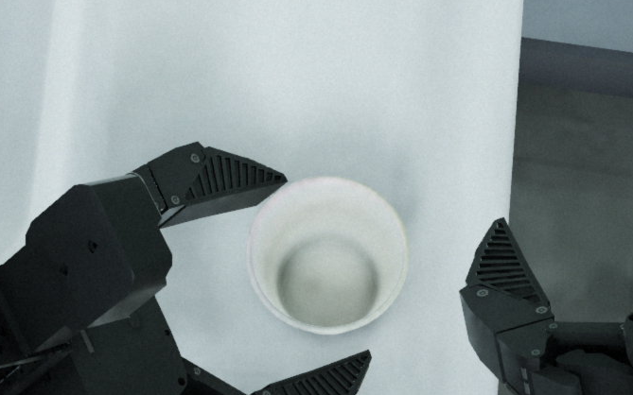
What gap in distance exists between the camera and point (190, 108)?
105.4cm

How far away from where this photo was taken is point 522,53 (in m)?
1.782

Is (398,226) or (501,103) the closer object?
(398,226)

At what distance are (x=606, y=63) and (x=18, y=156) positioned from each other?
2.446ft

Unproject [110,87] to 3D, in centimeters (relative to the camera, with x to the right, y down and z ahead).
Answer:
(-10.5, -5.6, 105.7)

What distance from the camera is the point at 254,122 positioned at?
1052 millimetres

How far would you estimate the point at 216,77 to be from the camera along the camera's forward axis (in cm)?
105.7

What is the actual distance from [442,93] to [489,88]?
24 millimetres

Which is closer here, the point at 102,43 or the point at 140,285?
the point at 140,285

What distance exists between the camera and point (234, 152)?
1048 millimetres

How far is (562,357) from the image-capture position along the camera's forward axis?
75.8cm

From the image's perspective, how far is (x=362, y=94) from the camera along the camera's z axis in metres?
1.055

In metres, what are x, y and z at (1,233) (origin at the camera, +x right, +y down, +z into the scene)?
(-0.175, 0.020, 1.154)

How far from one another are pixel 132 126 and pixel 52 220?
0.252 meters

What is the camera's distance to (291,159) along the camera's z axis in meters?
1.048

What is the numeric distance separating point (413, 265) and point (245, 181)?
106mm

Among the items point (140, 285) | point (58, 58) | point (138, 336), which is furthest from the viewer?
point (58, 58)

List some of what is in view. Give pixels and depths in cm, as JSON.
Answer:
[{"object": "white cup", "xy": [360, 250], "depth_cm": 102.9}]
